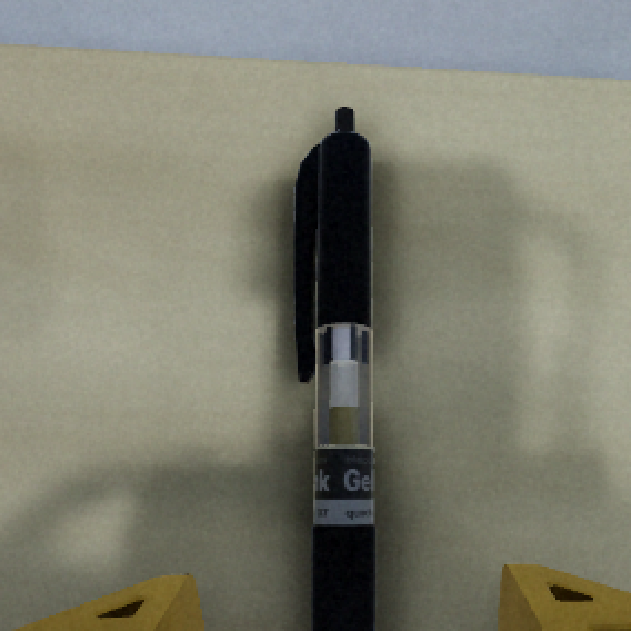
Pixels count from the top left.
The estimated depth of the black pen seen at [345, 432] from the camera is 5 inches.
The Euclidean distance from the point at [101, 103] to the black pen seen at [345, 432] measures 4 inches.
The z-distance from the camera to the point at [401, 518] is 5 inches.
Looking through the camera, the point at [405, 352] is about 5 inches away.
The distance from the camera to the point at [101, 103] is 6 inches.
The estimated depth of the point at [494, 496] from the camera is 5 inches.
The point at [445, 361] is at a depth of 5 inches.
